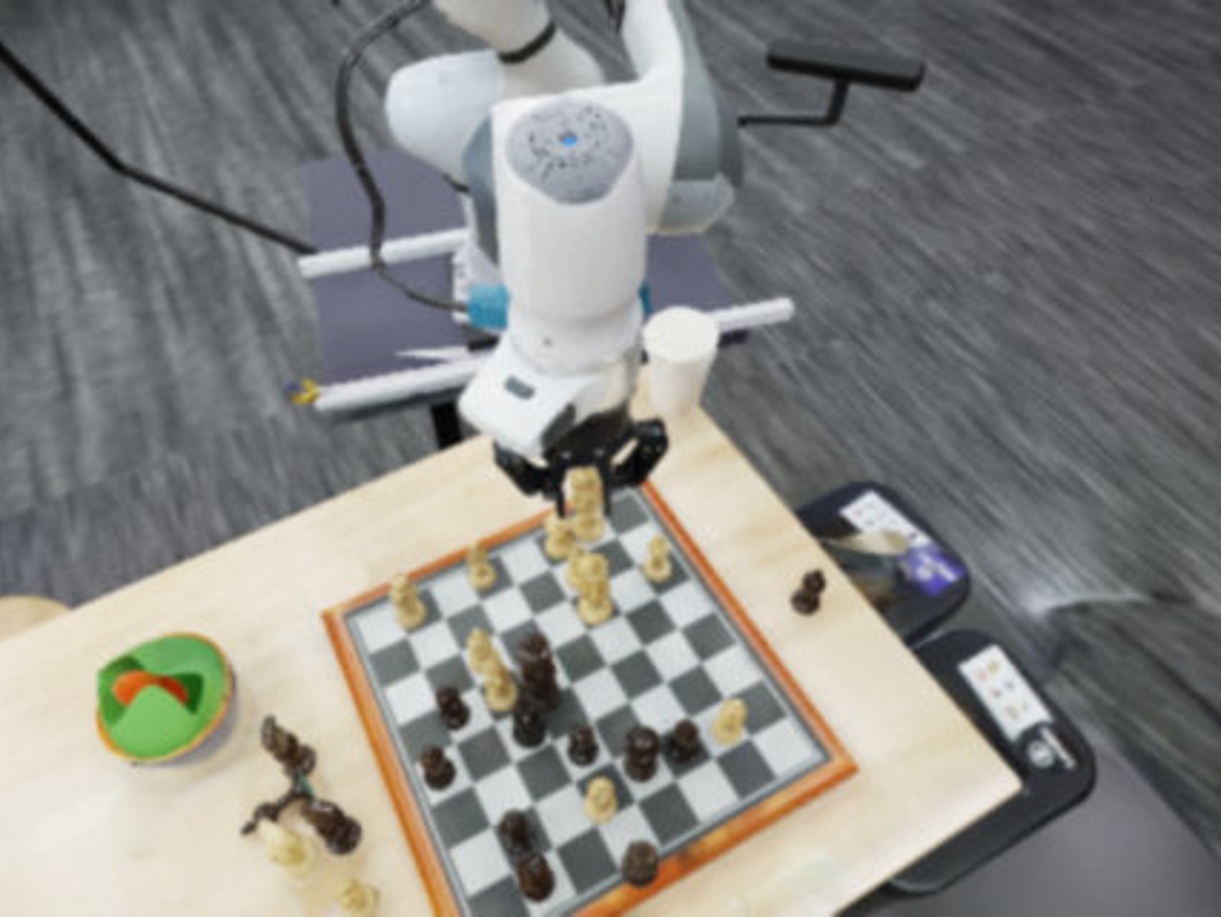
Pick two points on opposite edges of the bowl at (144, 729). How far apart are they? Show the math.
Physical size ≈ 11.4 cm
Opposite edges: (103, 724), (222, 665)
Size in the image = √((222 − 103)² + (724 − 665)²) = 133 px
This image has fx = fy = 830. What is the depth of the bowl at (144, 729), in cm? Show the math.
Depth = focal length × physical size ÷ size in the image = 830 × 11.4 ÷ 133 = 71.1 cm
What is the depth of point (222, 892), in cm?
70.6
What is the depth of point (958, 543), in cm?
200.2
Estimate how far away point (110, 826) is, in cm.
74.1
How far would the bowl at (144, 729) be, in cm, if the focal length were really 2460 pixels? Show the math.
Depth = focal length × physical size ÷ size in the image = 2460 × 11.4 ÷ 133 = 210.9 cm
